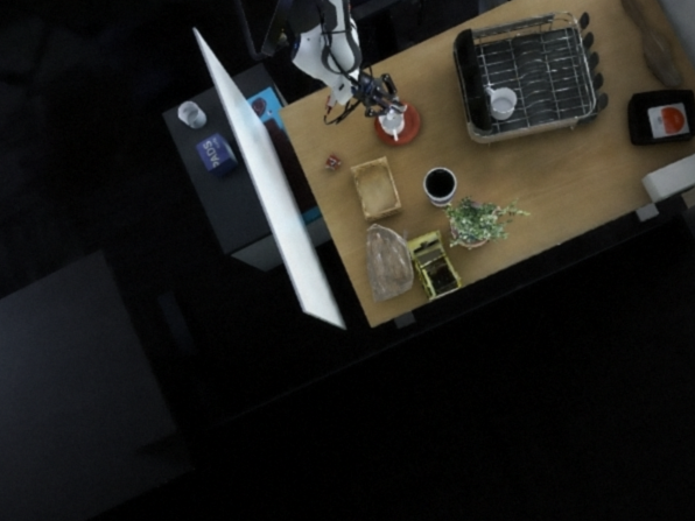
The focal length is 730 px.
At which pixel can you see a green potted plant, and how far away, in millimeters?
(470, 226), 1977 millimeters

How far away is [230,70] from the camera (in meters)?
3.15

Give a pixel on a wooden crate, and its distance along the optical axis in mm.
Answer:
[366, 175], 2212 mm

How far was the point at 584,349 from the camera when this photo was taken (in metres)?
2.80

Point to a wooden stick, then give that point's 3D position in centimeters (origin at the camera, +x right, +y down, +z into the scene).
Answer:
[661, 57], at (91.8, -59.3, 212.4)

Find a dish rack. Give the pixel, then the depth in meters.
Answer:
[493,138], 2.072 meters

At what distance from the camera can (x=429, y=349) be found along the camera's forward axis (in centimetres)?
288.3

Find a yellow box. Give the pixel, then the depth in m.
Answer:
(432,247), 2.075 m

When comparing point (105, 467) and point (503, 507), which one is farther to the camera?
point (503, 507)

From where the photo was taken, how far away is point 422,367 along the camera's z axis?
113.30 inches

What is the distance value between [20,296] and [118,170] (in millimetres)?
942

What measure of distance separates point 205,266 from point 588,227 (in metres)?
1.60

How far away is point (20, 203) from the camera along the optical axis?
10.525 ft

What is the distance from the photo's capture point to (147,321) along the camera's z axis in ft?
10.04

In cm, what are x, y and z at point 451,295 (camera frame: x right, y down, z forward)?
(41.4, 13.9, 289.7)

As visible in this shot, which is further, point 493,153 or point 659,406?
point 659,406

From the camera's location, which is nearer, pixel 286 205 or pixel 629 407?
pixel 286 205

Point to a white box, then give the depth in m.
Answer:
(686,168), 2.028 m

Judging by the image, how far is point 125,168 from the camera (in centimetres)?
316.0

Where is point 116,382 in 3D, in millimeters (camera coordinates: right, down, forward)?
(-715, 379, 2286)

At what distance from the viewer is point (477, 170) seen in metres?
2.17

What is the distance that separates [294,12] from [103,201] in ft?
4.25

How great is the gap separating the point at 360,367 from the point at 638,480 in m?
1.13
